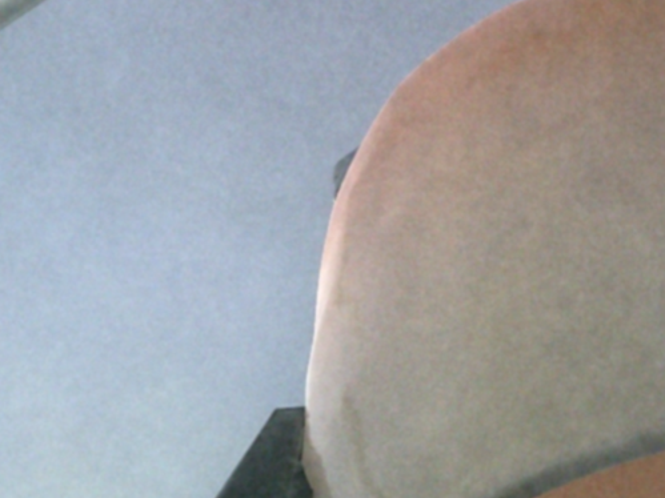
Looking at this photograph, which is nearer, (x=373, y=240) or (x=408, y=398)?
(x=408, y=398)

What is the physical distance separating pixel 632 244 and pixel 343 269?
0.042 metres

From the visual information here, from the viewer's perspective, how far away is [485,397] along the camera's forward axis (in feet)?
0.305

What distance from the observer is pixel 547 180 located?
111 mm

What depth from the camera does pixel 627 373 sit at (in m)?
0.086

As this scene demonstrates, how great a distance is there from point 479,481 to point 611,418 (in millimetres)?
11

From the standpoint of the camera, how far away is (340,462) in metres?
0.107

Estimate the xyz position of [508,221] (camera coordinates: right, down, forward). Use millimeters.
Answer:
(16, -3, 109)

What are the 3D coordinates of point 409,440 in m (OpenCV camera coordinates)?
(0.006, 0.016, 0.097)

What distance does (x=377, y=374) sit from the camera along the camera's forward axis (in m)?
0.109

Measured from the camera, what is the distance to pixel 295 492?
11.3cm

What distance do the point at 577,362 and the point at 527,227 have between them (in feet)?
0.065

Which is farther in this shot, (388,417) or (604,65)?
(604,65)

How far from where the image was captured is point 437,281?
110 mm

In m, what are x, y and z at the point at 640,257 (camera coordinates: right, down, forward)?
(0.025, 0.001, 0.096)

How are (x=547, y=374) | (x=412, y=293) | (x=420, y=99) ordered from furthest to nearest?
1. (x=420, y=99)
2. (x=412, y=293)
3. (x=547, y=374)

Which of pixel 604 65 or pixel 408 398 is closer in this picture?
pixel 408 398

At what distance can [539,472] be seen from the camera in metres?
0.084

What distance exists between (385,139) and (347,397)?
4.2 cm

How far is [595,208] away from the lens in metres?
0.104

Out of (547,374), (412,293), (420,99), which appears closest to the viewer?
(547,374)

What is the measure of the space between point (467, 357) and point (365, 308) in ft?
0.076

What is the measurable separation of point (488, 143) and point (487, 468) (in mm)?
44
